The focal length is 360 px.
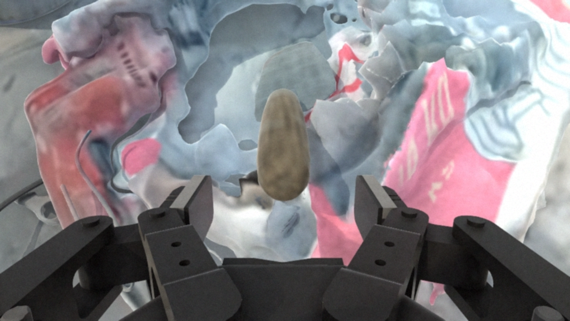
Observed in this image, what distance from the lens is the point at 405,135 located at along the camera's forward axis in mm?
243

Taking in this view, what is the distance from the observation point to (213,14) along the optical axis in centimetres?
40.0

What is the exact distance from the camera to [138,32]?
1.138 feet

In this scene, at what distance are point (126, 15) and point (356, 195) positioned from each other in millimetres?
293

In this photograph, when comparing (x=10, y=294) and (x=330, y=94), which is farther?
(x=330, y=94)

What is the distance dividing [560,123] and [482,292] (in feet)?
0.91

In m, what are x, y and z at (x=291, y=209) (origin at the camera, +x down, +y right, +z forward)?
(0.040, 0.005, 0.291)

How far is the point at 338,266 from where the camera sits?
0.09 metres

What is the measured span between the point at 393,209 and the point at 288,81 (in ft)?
0.90

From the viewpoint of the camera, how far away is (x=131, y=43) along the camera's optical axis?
355 mm

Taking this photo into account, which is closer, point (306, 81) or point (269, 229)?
point (269, 229)

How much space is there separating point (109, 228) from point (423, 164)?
23.1 centimetres

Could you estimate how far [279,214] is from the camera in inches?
11.44

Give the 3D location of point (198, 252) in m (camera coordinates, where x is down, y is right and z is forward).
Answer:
(0.021, -0.020, 0.084)

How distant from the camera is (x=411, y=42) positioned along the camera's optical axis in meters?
0.26

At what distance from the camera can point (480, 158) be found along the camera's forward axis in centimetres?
30.4
